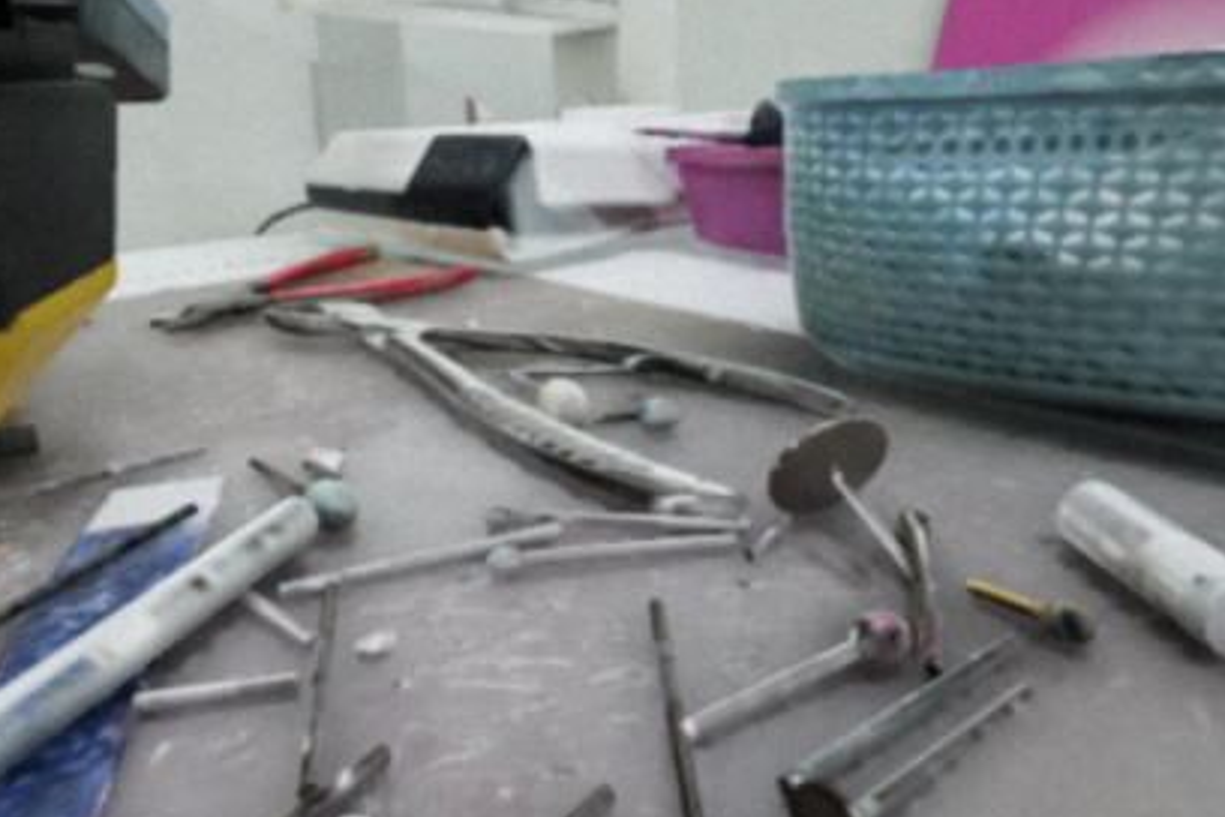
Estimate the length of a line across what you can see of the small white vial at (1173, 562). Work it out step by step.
Real span ≈ 1.1 cm
Endpoints: (1149, 602), (1191, 534)
Span in the image = √((1191 - 1149)² + (602 - 534)²) = 80 px
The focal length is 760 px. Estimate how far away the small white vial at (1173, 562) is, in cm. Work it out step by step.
Depth = focal length × real span / span in the image = 760 × 1.1 / 80 = 10.5 cm
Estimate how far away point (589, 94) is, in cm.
49.4
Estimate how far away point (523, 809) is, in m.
0.084
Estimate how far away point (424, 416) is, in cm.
19.7
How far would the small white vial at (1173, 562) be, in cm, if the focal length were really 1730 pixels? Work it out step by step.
Depth = focal length × real span / span in the image = 1730 × 1.1 / 80 = 23.8 cm
